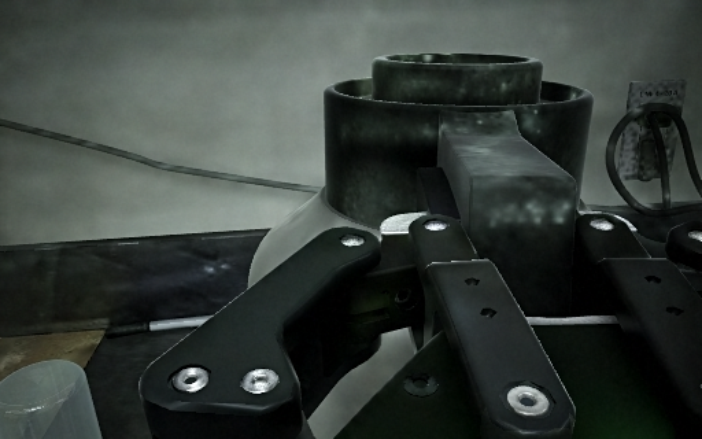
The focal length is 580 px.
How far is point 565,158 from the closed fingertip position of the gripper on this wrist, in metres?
0.039

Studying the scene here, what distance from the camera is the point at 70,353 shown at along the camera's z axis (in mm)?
628

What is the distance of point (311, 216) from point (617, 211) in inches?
21.66

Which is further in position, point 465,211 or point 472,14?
point 472,14

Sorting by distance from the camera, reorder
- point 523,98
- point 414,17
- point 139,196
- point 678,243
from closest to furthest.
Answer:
point 678,243 → point 523,98 → point 414,17 → point 139,196

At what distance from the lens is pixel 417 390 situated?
0.277 feet

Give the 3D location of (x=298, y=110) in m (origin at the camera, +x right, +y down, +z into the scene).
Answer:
(-0.056, -0.116, 0.621)

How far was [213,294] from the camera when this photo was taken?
26.52 inches

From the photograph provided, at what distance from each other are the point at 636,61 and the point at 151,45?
0.514 meters

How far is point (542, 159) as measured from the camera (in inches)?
5.44

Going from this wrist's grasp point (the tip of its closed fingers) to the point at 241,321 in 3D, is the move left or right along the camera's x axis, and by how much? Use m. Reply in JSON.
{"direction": "left", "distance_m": 0.055}

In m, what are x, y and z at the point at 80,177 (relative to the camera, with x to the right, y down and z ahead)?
(-0.290, -0.045, 0.625)

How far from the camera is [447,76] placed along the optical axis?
0.620 feet

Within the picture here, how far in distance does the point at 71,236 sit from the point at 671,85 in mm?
684

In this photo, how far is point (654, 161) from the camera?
2.222 ft

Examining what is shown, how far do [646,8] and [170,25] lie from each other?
1.618 ft

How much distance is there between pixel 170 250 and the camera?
2.128ft

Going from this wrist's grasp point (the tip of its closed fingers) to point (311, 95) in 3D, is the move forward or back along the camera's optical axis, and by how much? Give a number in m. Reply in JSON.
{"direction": "forward", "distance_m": 0.445}

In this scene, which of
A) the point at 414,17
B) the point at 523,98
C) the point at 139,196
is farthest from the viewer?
the point at 139,196

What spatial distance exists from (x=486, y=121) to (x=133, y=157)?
499 mm

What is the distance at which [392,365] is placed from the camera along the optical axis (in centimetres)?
17.2

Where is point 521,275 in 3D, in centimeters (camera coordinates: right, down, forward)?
(3.6, 1.2, 12.5)

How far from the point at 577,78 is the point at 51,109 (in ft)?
1.826

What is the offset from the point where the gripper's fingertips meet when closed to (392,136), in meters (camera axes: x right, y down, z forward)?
(-0.024, -0.019, 0.012)

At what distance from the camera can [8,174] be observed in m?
0.617

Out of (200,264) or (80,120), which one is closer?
(80,120)

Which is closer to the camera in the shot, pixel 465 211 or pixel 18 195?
pixel 465 211
